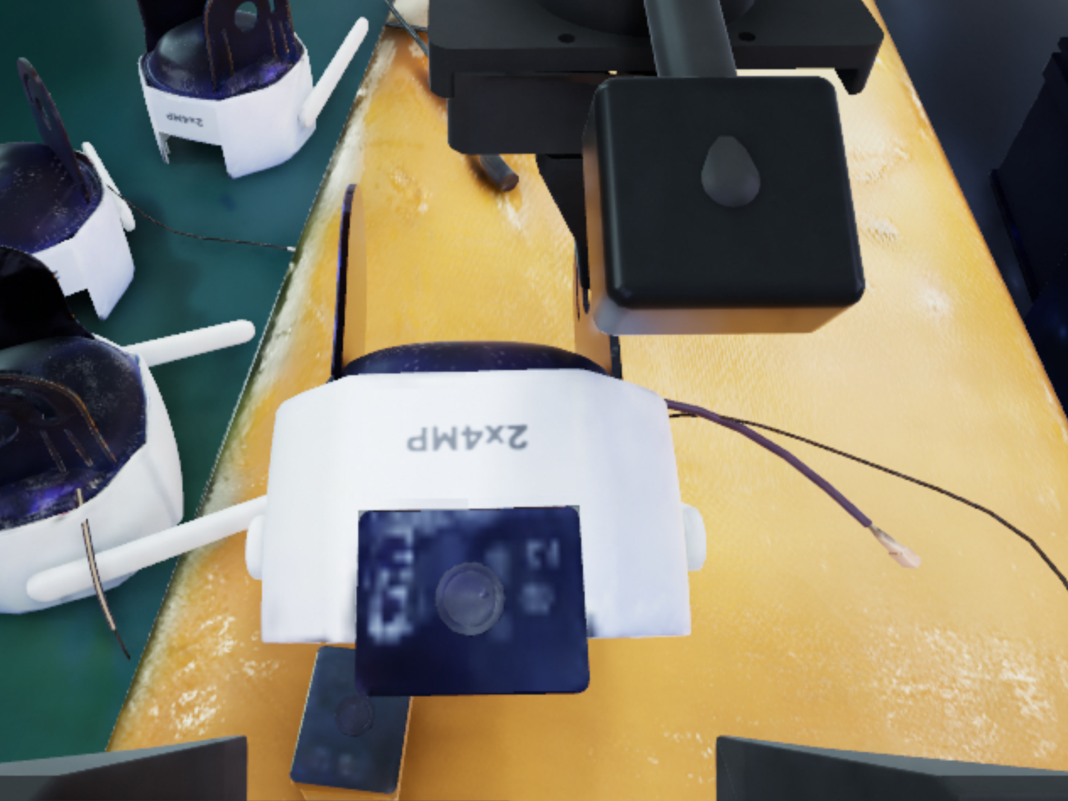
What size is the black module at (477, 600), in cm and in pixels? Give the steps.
Actual size ≈ 5.2 cm
Endpoints: (356, 603), (584, 599)
Size in the image = √((584 − 356)² + (603 − 599)²) = 228 px
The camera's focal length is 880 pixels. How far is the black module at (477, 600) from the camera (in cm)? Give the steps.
Depth = focal length × actual size ÷ size in the image = 880 × 5.2 ÷ 228 = 20.1 cm
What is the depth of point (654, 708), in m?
0.379
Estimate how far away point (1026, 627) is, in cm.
40.7
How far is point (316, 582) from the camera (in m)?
0.216
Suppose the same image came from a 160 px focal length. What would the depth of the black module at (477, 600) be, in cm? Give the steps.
Depth = focal length × actual size ÷ size in the image = 160 × 5.2 ÷ 228 = 3.6 cm
